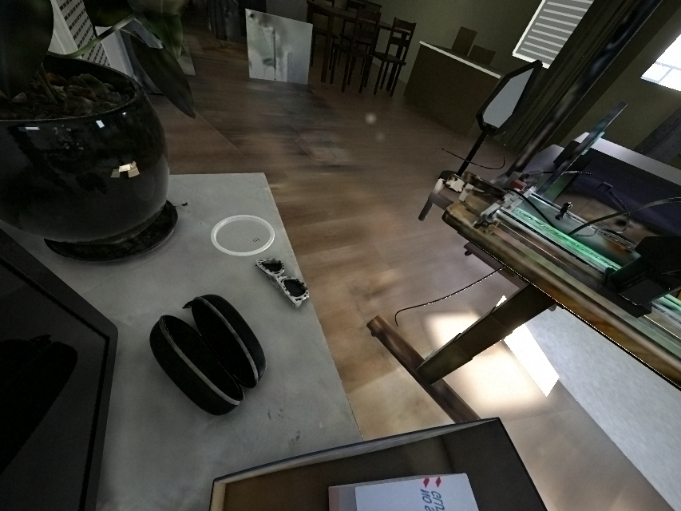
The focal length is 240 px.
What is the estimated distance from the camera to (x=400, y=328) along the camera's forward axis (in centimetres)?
112.9

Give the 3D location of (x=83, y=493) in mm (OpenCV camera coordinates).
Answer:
(-217, 201, 207)

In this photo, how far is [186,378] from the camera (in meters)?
0.266

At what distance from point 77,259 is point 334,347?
2.710 feet

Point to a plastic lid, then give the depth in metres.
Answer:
(255, 234), 0.509 metres

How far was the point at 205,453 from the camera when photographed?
0.908 feet

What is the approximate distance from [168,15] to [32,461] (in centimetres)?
45.0

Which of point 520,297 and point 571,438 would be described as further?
point 571,438

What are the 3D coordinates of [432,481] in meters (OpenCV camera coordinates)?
(0.084, 0.206, 0.218)

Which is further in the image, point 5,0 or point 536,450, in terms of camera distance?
point 536,450

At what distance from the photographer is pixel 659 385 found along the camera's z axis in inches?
47.55

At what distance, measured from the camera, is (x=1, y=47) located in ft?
0.683

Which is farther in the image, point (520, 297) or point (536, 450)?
point (536, 450)

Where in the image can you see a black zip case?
(224, 354)

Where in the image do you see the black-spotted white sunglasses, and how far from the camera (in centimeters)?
(271, 270), 43.3 centimeters

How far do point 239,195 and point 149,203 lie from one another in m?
0.229

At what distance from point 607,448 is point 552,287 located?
44.42 inches

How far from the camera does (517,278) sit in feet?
4.639

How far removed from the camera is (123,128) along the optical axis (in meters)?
0.292

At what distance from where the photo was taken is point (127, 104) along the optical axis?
11.78 inches
